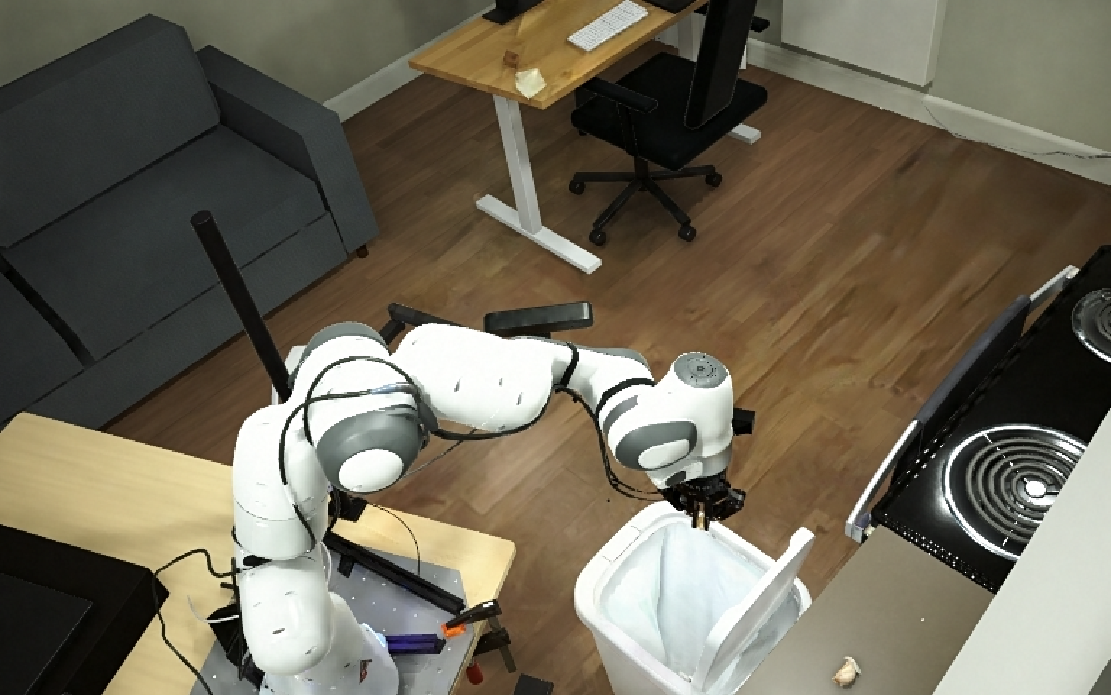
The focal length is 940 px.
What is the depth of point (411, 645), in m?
1.530
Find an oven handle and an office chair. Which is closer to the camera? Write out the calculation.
Oven handle: at (852, 526), depth ≈ 148.2 cm
Office chair: at (670, 113), depth ≈ 296.0 cm
Compare the depths: 148.2 < 296.0
Answer: oven handle
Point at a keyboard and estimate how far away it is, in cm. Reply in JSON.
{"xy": [588, 38], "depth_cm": 286.0}
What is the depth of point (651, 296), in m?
3.111
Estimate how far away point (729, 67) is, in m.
2.733
